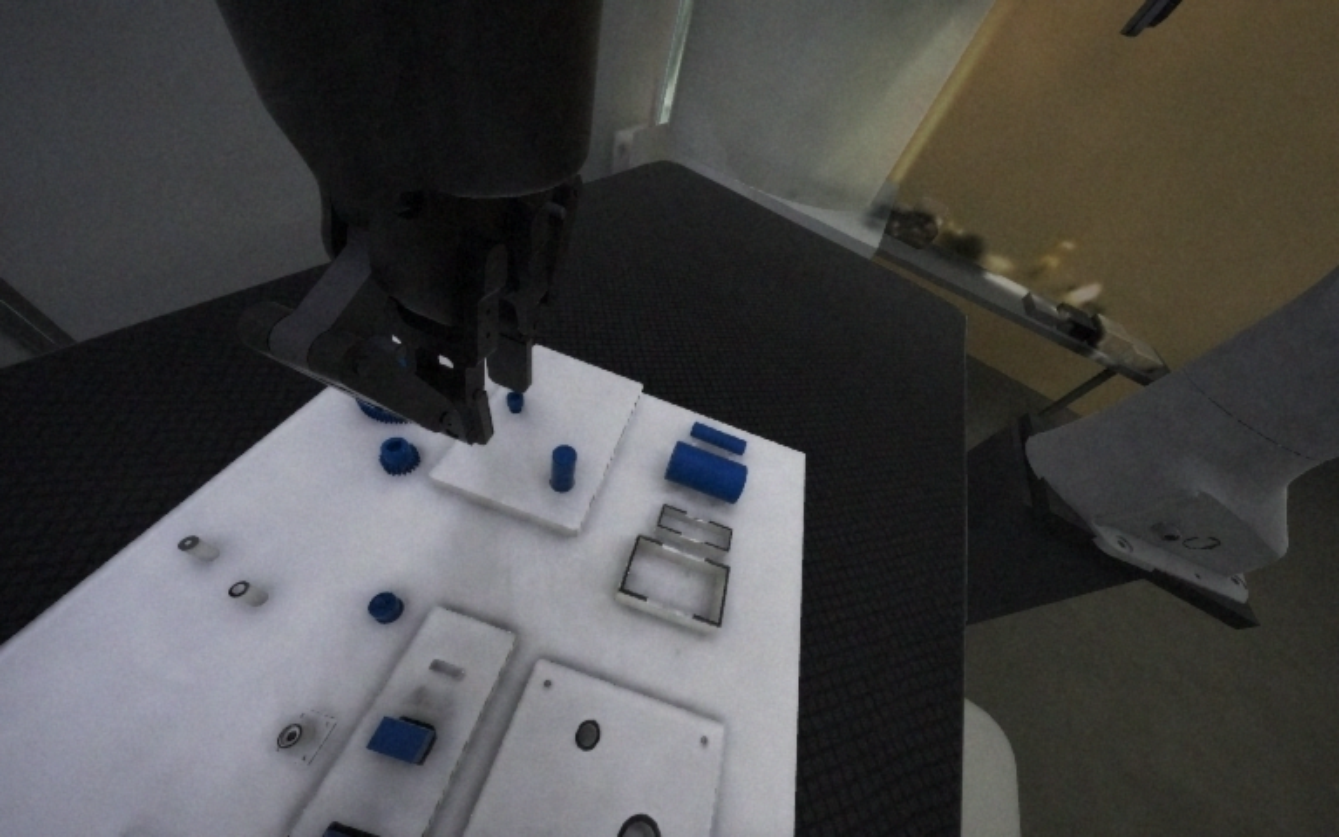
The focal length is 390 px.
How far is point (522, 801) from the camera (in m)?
0.182
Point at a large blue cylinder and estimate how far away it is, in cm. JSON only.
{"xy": [687, 469], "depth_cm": 29.7}
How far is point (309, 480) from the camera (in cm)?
25.2
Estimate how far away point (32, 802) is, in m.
0.155
